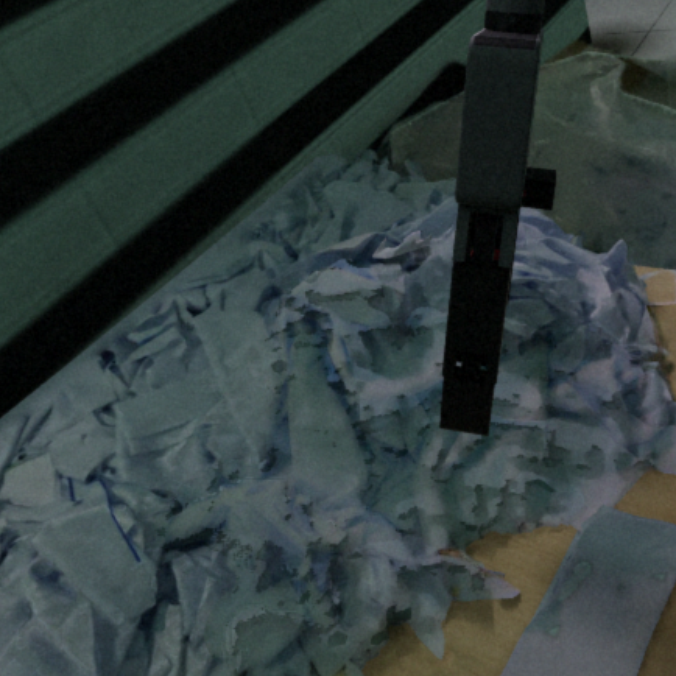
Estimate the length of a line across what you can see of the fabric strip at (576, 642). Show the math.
Physical size ≈ 9.6 cm
Endpoints: (529, 622), (639, 669)
Size in the image = √((639 − 529)² + (669 − 622)²) = 120 px
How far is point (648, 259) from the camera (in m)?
1.15
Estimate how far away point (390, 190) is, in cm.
103.9
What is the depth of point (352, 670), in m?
0.67
